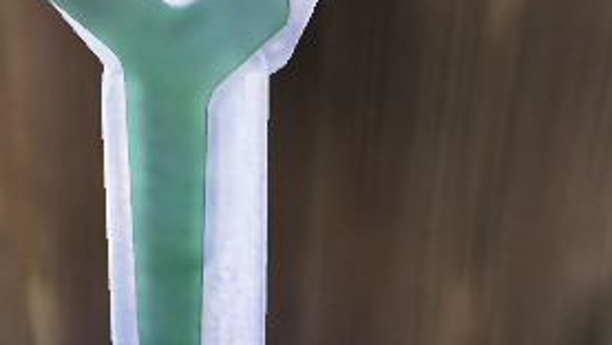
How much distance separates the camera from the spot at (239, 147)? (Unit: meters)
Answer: I'd say 0.163 m.
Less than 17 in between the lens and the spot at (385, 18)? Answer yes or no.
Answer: yes
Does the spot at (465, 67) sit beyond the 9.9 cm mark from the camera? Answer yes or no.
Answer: yes
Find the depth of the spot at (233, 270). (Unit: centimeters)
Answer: I'd estimate 17.3 cm.
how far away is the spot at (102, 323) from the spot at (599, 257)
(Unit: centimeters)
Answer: 10.6 cm or so.
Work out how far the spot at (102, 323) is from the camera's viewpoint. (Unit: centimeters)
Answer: Looks like 22.7 cm.
